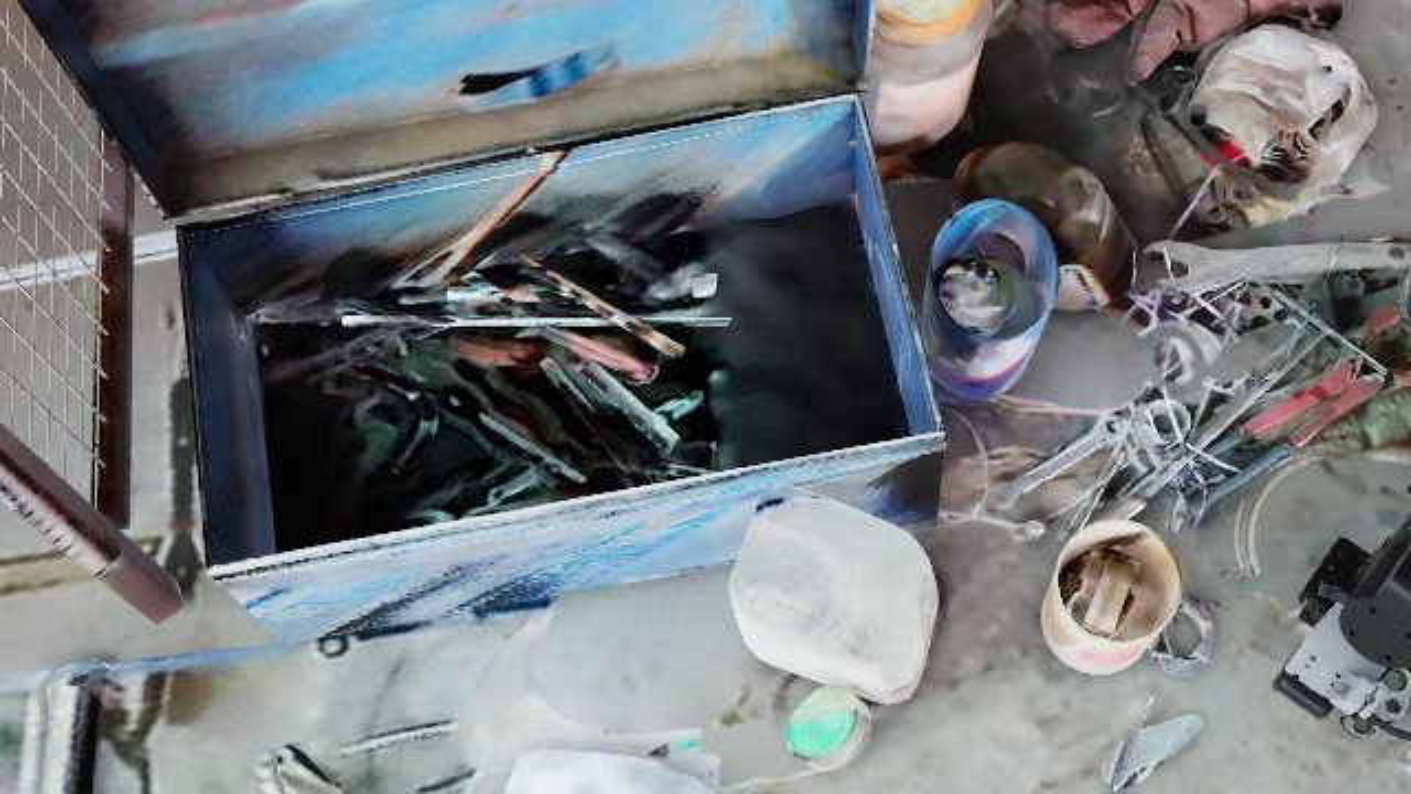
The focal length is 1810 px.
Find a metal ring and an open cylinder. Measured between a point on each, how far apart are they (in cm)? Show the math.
Metal ring: at (1200, 620), depth ≈ 136.5 cm
Open cylinder: at (1103, 662), depth ≈ 132.2 cm
Difference in the image plane ≈ 8.6 cm
Depth difference = 136.5 − 132.2 = 4.3 cm
Straight-line distance = √(difference in the image plane² + depth difference²) = √(8.6² + 4.3²) = 9.6 cm
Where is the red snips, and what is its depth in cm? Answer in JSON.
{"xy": [1301, 417], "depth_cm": 141.1}
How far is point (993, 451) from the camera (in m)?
1.43
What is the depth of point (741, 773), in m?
1.35
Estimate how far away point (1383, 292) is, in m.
1.46
